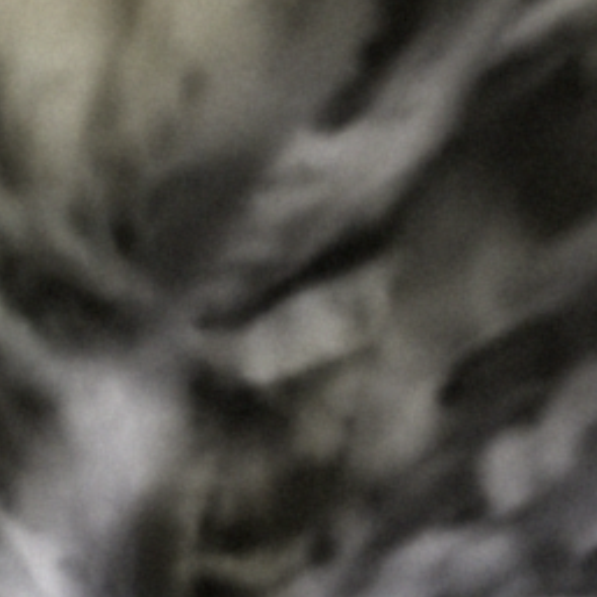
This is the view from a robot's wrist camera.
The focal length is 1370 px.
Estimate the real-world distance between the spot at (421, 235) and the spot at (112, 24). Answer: 0.030 metres
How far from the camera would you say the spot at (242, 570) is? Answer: 0.114 metres
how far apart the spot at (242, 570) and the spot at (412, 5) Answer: 0.048 metres
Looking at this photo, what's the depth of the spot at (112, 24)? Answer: 0.099 metres
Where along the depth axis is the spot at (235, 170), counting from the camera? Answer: 0.101 metres
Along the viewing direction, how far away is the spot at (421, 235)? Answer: 0.112 metres
